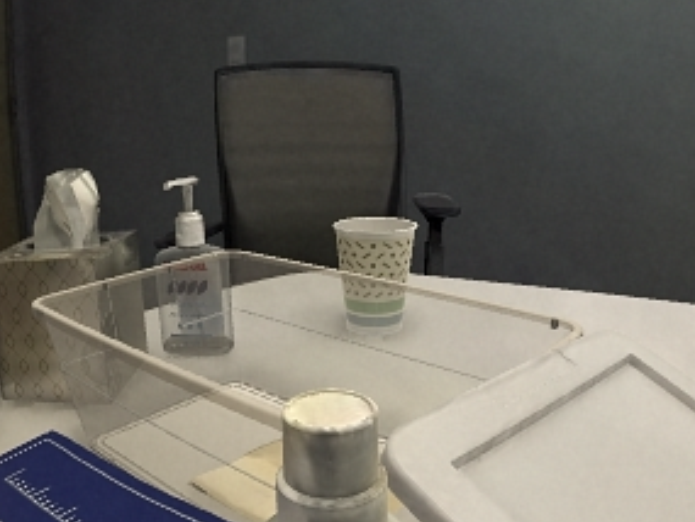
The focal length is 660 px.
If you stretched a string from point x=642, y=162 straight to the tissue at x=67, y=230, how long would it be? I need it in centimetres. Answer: 157.8 centimetres
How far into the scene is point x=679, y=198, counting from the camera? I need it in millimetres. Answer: 1665 millimetres
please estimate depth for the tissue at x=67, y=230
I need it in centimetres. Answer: 53.4 centimetres
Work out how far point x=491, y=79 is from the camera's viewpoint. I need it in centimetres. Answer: 180.5 centimetres
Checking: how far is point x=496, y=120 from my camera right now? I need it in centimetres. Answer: 182.7 centimetres
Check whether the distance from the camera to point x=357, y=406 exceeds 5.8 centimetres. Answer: Yes
